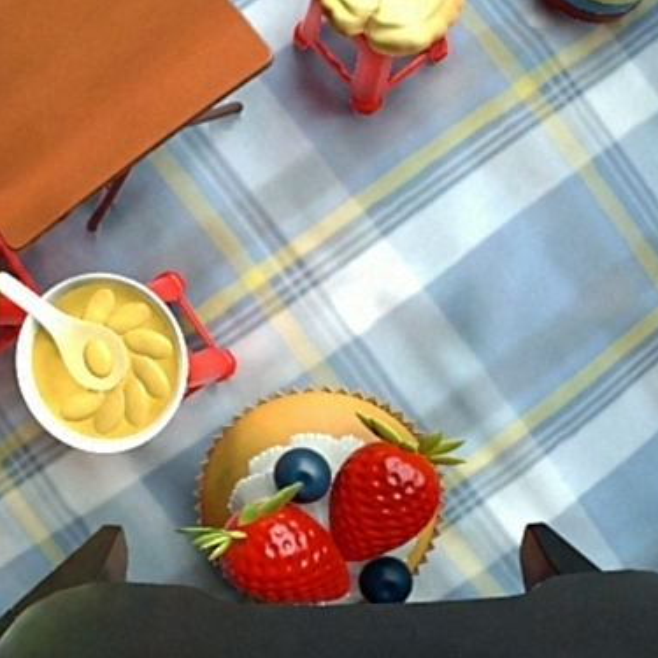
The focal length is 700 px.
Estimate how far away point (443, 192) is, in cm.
22.0
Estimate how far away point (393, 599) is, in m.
0.155
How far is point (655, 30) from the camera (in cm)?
22.2
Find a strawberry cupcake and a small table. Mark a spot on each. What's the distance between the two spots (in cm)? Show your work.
Strawberry cupcake: at (295, 500), depth ≈ 15.5 cm
Small table: at (65, 86), depth ≈ 14.9 cm
Gap across the image ≈ 10.8 cm
Depth gap = 15.5 - 14.9 = 0.6 cm
Distance = √(gap across the image² + depth gap²) = √(10.8² + 0.6²) = 10.8 cm
